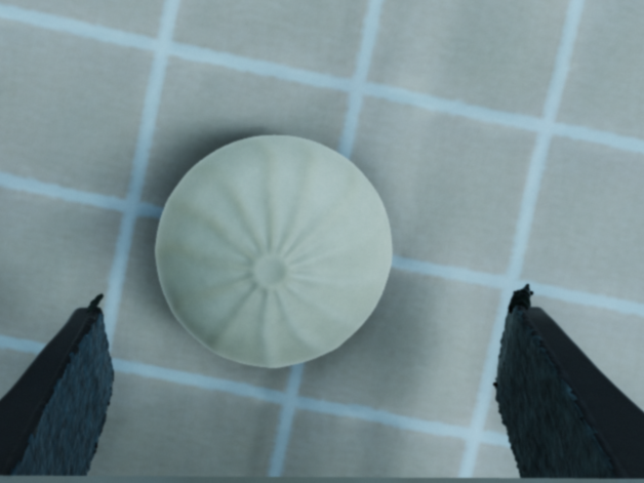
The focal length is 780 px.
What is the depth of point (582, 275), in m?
0.191
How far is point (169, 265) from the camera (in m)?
0.160
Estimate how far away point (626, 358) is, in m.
0.193
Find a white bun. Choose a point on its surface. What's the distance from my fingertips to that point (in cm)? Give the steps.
Where the fingertips would meet: at (305, 332), depth ≈ 15.9 cm
White bun: at (257, 288), depth ≈ 15.0 cm
Forward = object depth − fingertip depth = 15.0 − 15.9 = -0.9 cm
Right of the fingertips ≈ -0.9 cm
Down from the fingertips ≈ -1.0 cm
Distance = √(forward² + right² + down²) = √((-0.9)² + (-0.9)² + (-1.0)²) = 1.6 cm
